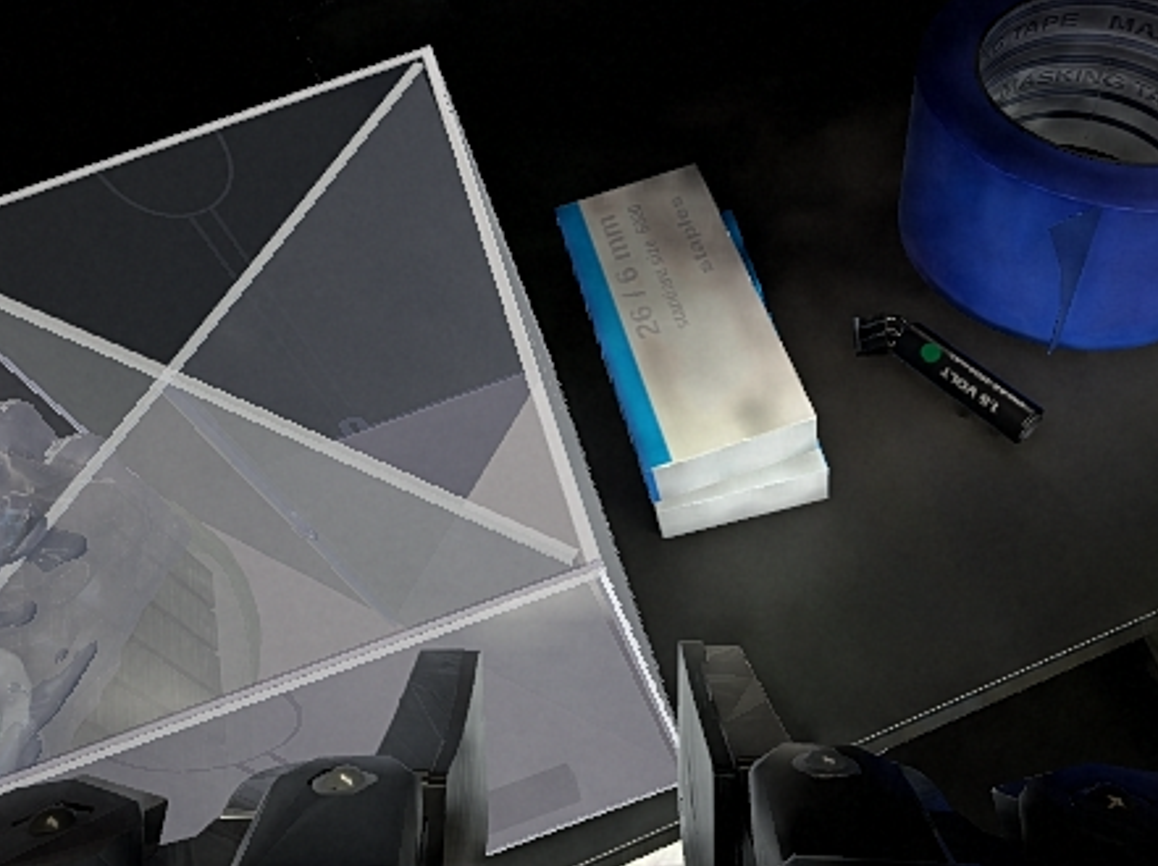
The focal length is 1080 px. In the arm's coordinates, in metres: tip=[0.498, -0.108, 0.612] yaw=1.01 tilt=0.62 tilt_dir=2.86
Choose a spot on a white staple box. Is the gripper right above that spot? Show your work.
White staple box: at (678, 510)
Going straight down, the gripper lands: below the picture
Offset right in the picture ≈ -0.002 m
Offset up in the picture ≈ 0.114 m
Picture right, in the arm's axes = (cos(yaw), sin(yaw)) = (cos(1.01), sin(1.01)) = (0.532, 0.847)
Picture up, in the arm's axes = (-sin(yaw), cos(yaw)) = (-0.847, 0.532)
Move = offset right · picture right + offset up · picture up = -0.002 · (0.532, 0.847) + 0.114 · (-0.847, 0.532) = (-0.098, 0.059) m
New position = tip + move = (0.498, -0.108) + (-0.098, 0.059) = (0.400, -0.049) m
Length of the move = √((-0.098)² + 0.059²) = 0.114 m
Lined up (within 0.02 m)? 0.114 ≥ 0.02, so no
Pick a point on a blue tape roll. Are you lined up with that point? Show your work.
Blue tape roll: at (1077, 45)
Going straight down, the gripper lands: below the picture
Offset right in the picture ≈ 0.150 m
Offset up in the picture ≈ 0.258 m
Picture right, in the arm's axes = (cos(yaw), sin(yaw)) = (cos(1.01), sin(1.01)) = (0.532, 0.847)
Picture up, in the arm's axes = (-sin(yaw), cos(yaw)) = (-0.847, 0.532)
Move = offset right · picture right + offset up · picture up = 0.150 · (0.532, 0.847) + 0.258 · (-0.847, 0.532) = (-0.139, 0.264) m
New position = tip + move = (0.498, -0.108) + (-0.139, 0.264) = (0.359, 0.156) m
Length of the move = √((-0.139)² + 0.264²) = 0.298 m
Lined up (within 0.02 m)? 0.298 ≥ 0.02, so no
